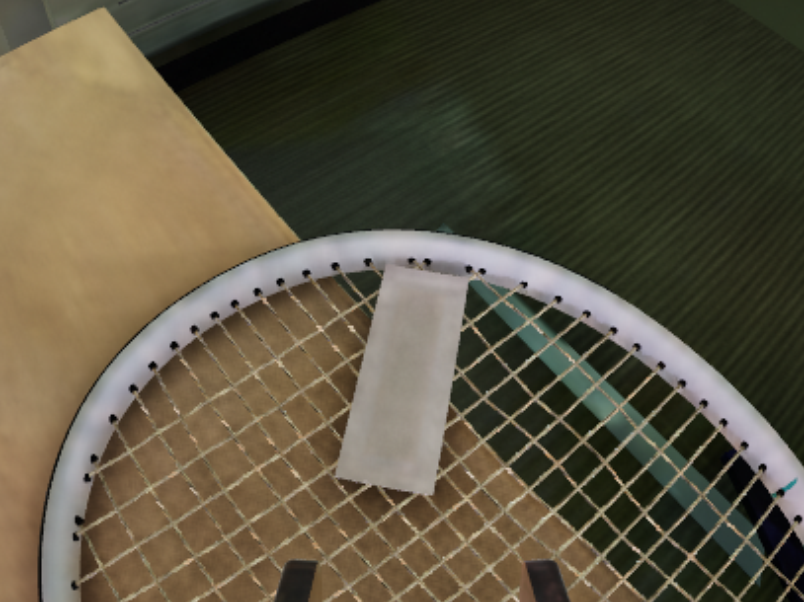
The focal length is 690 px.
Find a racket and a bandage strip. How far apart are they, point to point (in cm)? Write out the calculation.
Racket: pixel (702, 379), depth ≈ 25.4 cm
Bandage strip: pixel (394, 413), depth ≈ 25.0 cm
Difference in the image plane ≈ 12.3 cm
Depth difference = 25.4 − 25.0 = 0.4 cm
Straight-line distance = √(difference in the image plane² + depth difference²) = √(12.3² + 0.4²) = 12.3 cm
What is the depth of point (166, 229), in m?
0.316
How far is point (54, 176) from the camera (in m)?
0.334
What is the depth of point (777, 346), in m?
1.150
